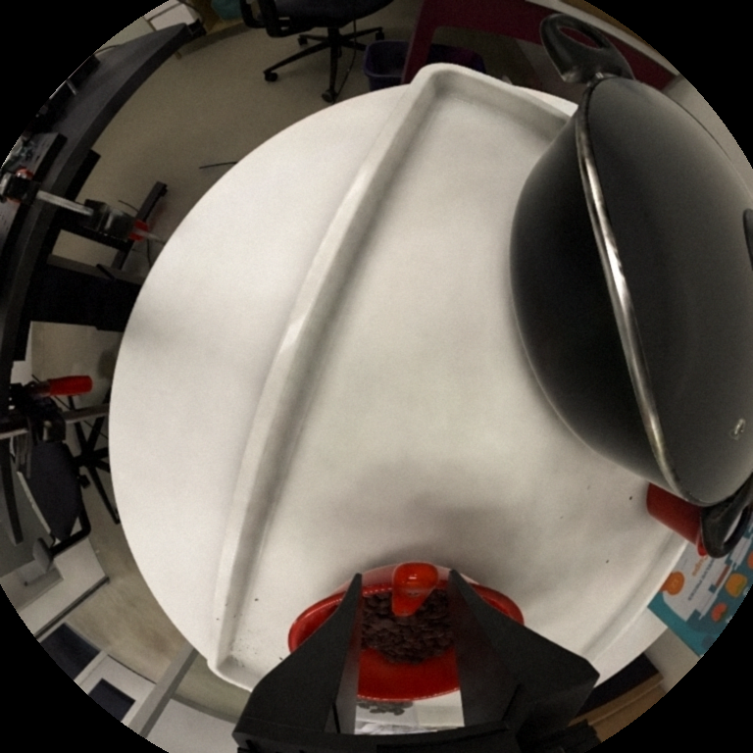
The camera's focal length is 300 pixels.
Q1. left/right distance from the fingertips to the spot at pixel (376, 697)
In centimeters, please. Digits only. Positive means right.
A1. -1.2

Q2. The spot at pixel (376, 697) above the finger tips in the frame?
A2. no

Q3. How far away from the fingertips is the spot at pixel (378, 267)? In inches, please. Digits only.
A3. 6.8

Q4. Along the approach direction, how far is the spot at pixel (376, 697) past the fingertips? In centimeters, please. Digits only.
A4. 5.2

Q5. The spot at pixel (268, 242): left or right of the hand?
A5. left

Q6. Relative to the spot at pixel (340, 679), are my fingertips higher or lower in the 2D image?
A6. higher

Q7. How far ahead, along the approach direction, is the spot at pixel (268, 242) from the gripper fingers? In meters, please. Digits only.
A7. 0.055

